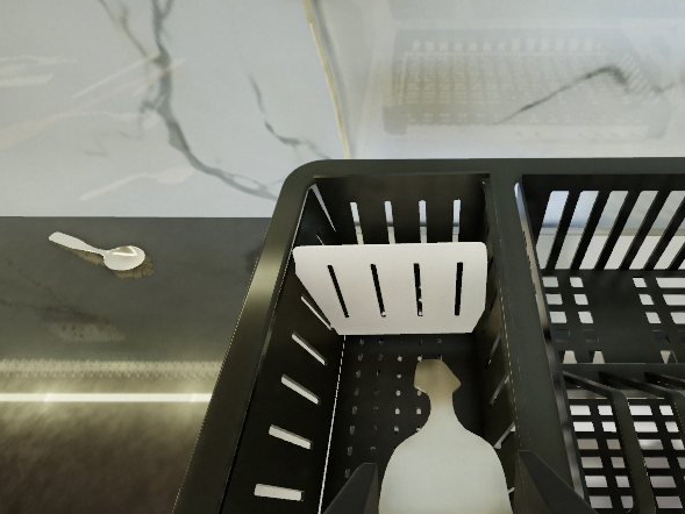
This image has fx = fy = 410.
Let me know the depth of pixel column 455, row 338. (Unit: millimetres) 251 millimetres
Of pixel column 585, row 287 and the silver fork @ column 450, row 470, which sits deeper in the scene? pixel column 585, row 287
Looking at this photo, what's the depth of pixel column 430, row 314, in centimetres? 22 centimetres
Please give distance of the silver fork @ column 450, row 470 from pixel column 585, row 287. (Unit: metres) 0.21 metres
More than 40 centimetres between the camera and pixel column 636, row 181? no
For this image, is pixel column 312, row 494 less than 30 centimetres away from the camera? yes
